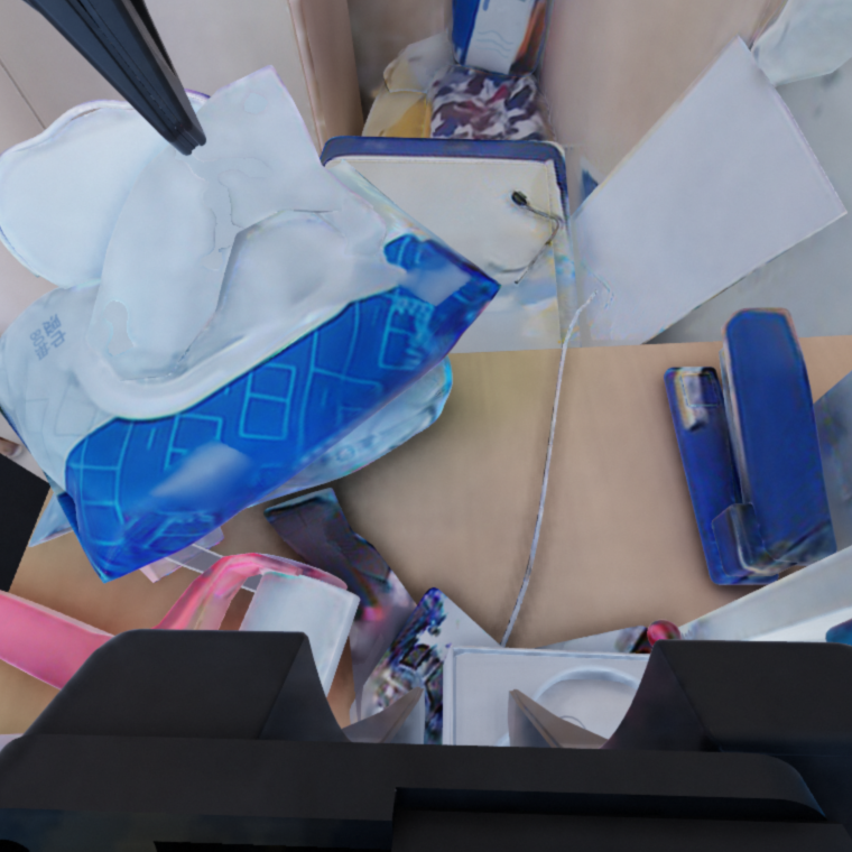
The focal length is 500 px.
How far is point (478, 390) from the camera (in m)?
0.291
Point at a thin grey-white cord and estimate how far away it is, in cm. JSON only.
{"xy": [507, 635], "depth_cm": 20.9}
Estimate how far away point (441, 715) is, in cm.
18.9
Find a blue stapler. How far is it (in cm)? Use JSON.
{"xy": [737, 437], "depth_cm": 23.6}
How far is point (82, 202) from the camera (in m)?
0.188
